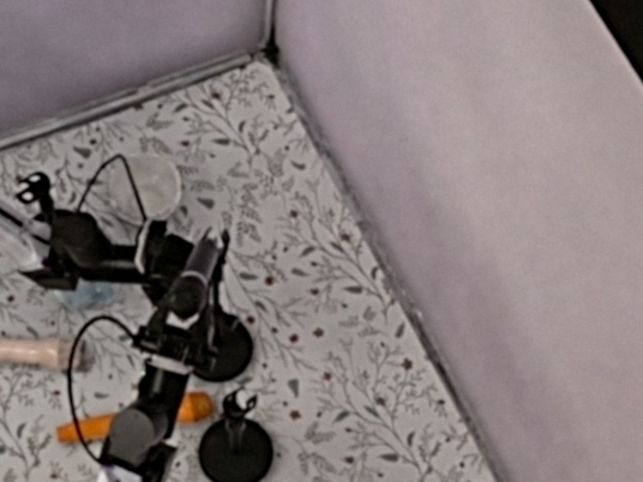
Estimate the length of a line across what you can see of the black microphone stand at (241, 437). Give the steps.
Physical span ≈ 10.7 cm
Edge pixels: (198, 452), (266, 430)
Span in the image = √((266 - 198)² + (452 - 430)²) = 71 px
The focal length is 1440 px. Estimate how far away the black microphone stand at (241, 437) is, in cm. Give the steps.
Depth = focal length · physical span / span in the image = 1440 · 10.7 / 71 = 217.0 cm
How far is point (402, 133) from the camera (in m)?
2.046
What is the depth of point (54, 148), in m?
2.384
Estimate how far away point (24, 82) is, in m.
2.338
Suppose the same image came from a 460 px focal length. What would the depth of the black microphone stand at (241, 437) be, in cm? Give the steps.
Depth = focal length · physical span / span in the image = 460 · 10.7 / 71 = 69.3 cm
